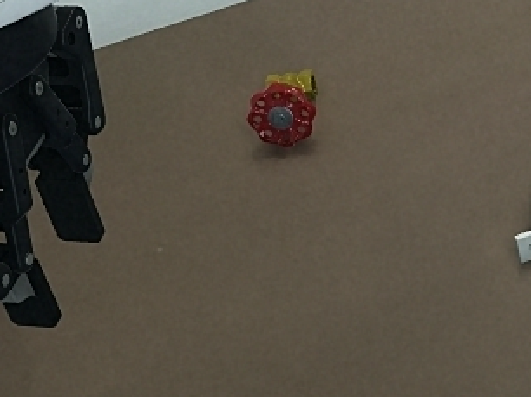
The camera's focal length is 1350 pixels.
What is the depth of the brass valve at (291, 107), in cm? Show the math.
Actual size ≈ 5.2 cm
Edge pixels: (250, 104), (315, 109)
Apparent size = √((315 - 250)² + (109 - 104)²) = 65 px
Depth = focal length × actual size / apparent size = 1350 × 5.2 / 65 = 108.0 cm
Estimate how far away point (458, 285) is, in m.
0.951
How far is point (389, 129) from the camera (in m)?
1.086
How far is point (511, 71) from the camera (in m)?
1.114
